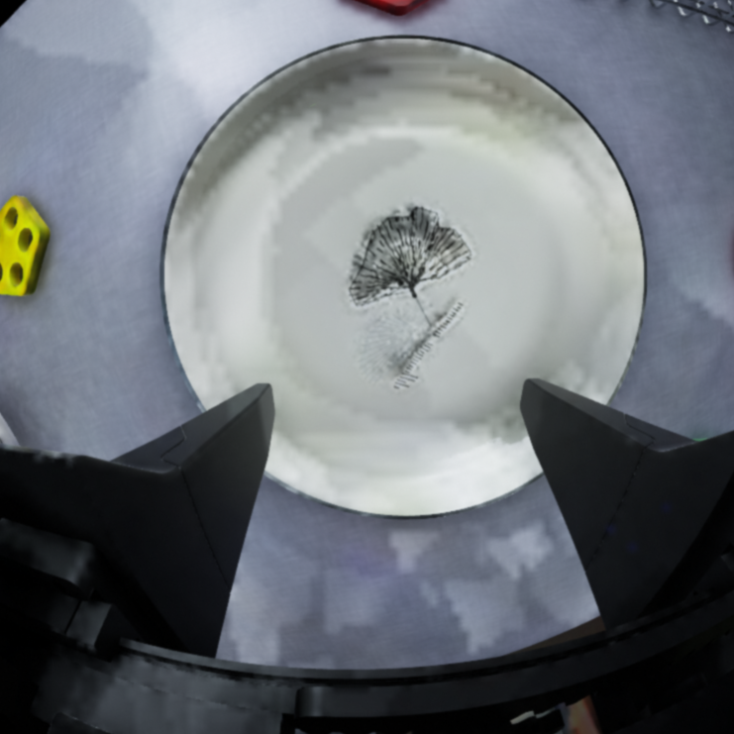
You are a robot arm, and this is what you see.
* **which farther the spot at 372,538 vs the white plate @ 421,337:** the spot at 372,538
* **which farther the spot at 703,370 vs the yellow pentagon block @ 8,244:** the spot at 703,370
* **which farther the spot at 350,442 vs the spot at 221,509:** the spot at 350,442
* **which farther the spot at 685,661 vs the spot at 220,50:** the spot at 220,50
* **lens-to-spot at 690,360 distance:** 0.162 m
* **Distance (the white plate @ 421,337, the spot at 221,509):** 0.100 m
